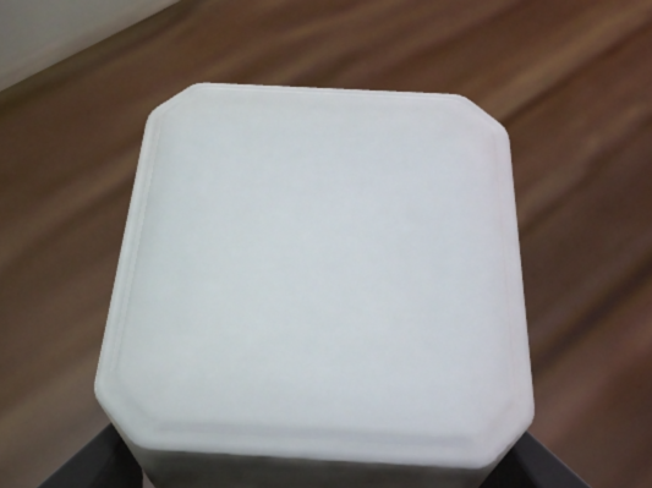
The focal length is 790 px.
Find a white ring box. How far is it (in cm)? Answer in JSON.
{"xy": [365, 229], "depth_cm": 9.5}
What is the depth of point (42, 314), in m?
0.20
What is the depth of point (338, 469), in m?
0.09
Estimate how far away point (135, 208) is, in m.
0.10
